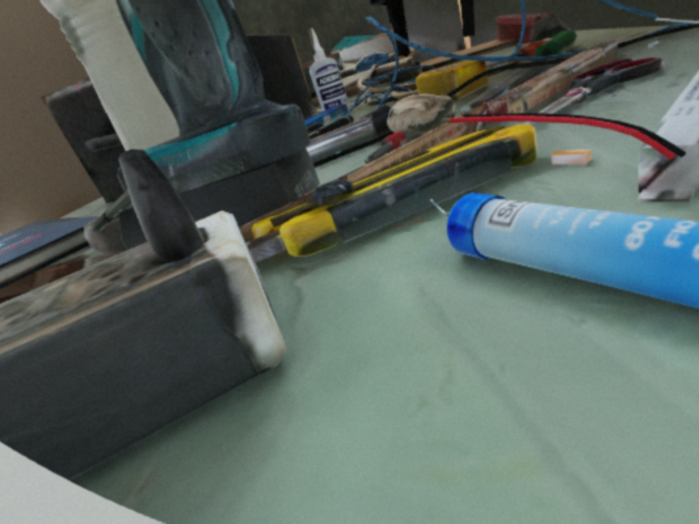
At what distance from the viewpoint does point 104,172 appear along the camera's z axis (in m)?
0.575

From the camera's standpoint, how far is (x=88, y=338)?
3.98 inches

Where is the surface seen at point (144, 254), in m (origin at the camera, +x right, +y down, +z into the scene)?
(-0.069, -0.002, 0.142)

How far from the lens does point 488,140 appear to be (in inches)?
8.69

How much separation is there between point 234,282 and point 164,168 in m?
0.149

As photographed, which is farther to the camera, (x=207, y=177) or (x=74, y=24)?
(x=74, y=24)

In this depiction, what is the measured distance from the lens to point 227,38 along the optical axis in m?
0.225

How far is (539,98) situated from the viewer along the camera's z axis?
1.132 feet

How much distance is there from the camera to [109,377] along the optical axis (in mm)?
106

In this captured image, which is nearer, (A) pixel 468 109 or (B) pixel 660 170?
(B) pixel 660 170

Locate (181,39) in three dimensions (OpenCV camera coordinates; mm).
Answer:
(-90, -119, 226)

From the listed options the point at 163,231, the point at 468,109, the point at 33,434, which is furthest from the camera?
the point at 468,109

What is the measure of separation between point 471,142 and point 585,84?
6.15 inches

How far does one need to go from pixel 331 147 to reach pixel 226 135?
0.605 feet

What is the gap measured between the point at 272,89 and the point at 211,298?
2.032 ft

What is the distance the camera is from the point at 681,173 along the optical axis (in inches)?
5.84

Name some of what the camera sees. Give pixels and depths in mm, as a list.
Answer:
- solder wire tube (569, 248): 116 mm
- yellow utility knife (311, 235): 194 mm
- blue notebook (20, 245): 387 mm

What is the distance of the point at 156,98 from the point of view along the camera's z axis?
0.365m
